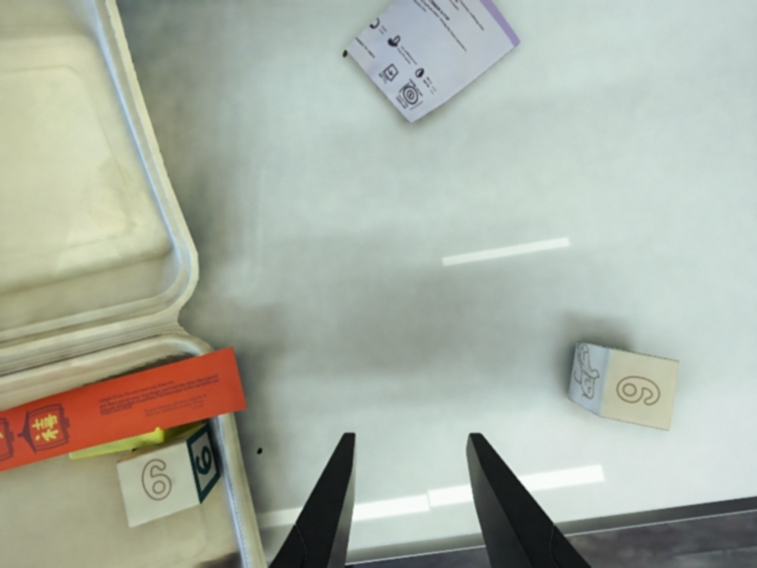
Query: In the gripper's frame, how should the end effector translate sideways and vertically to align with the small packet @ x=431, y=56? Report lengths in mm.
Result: It's 17mm to the right and 126mm up in the gripper's frame.
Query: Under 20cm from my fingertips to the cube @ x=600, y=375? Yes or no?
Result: yes
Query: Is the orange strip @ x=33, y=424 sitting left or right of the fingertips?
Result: Left, as far as I can tell.
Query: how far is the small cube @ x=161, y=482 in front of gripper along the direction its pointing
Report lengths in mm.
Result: Roughly 15mm ahead of the tips.
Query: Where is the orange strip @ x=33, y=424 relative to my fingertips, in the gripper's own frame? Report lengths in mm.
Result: Measured from the fingertips in the gripper's own frame, the orange strip @ x=33, y=424 lies 174mm to the left, 30mm down and 32mm forward.
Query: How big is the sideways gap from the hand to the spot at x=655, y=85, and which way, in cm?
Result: Around 13.8cm to the right.
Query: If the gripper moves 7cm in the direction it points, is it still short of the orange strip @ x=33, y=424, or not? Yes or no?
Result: no
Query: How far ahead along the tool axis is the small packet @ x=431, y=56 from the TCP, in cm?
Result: About 14.5cm along the axis.
